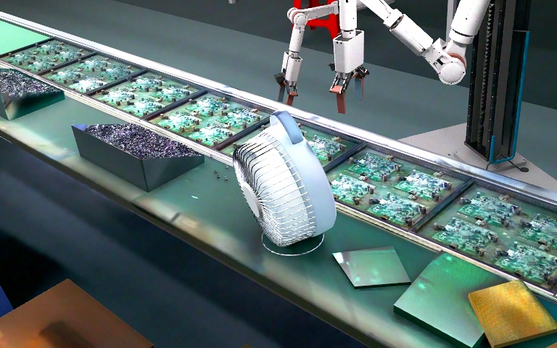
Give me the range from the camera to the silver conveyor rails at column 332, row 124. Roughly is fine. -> ~1.9 m.
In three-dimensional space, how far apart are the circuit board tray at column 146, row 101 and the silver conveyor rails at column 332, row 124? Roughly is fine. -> ~0.6 m.
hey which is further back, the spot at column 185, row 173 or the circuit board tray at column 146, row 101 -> The circuit board tray at column 146, row 101.
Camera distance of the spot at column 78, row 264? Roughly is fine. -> ~2.7 m.
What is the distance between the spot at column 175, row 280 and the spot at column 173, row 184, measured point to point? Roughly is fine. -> ~0.9 m.
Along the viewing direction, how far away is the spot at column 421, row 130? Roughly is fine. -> ~3.4 m.
